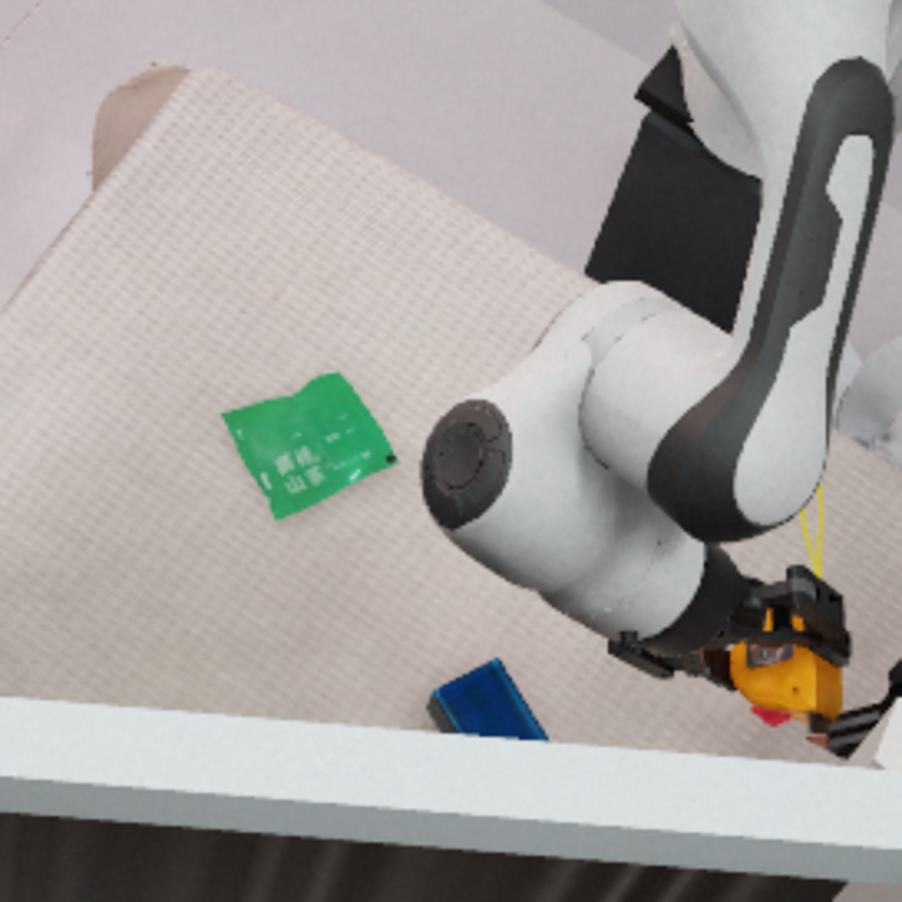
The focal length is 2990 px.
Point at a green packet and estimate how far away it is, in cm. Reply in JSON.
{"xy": [318, 444], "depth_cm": 206.8}
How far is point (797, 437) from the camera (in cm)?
155.3
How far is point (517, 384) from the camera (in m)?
1.61
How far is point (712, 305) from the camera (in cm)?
233.8
